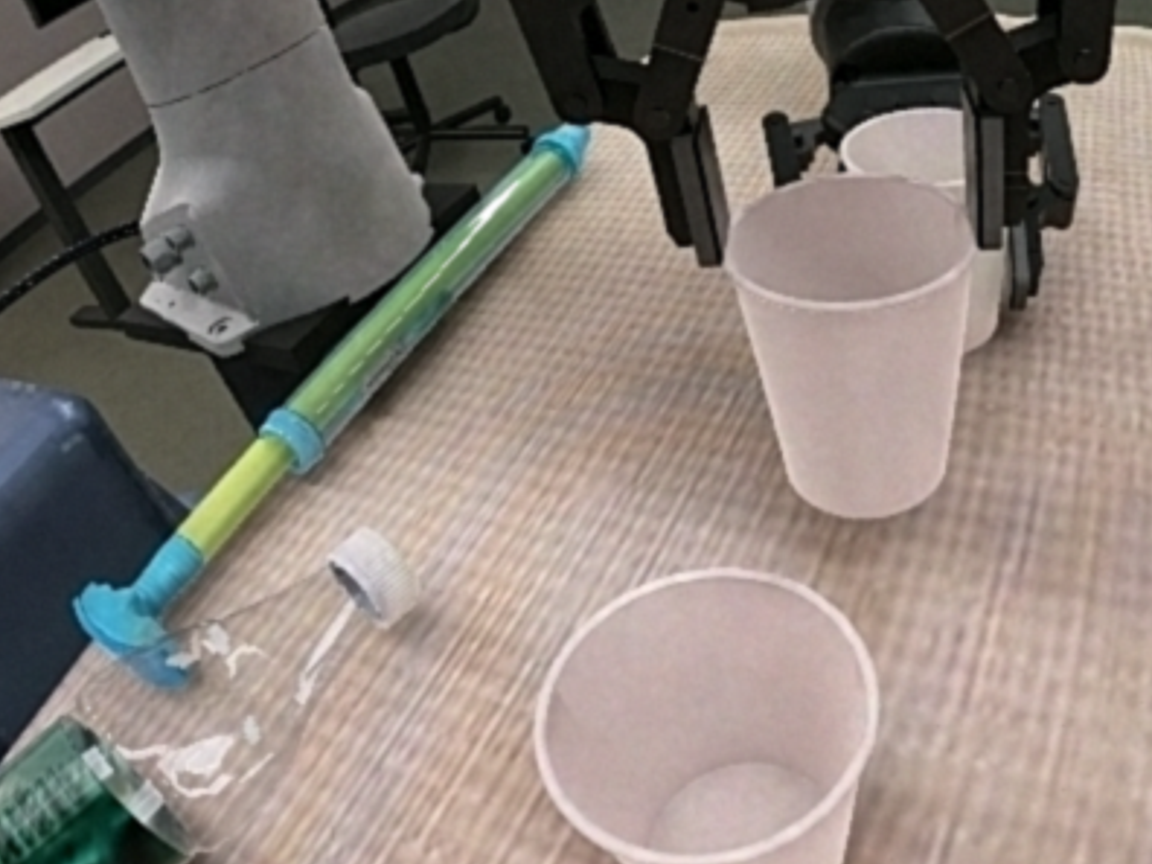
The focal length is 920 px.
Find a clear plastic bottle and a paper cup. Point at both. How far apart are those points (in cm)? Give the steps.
Clear plastic bottle: pixel (77, 804), depth ≈ 21.9 cm
Paper cup: pixel (880, 385), depth ≈ 21.7 cm
Difference across the image ≈ 24.3 cm
Depth difference = 21.9 - 21.7 = 0.2 cm
Distance = √(difference across the image² + depth difference²) = √(24.3² + 0.2²) = 24.3 cm
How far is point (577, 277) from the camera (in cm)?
46.2
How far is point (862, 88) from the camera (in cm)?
37.2
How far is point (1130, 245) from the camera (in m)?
0.37
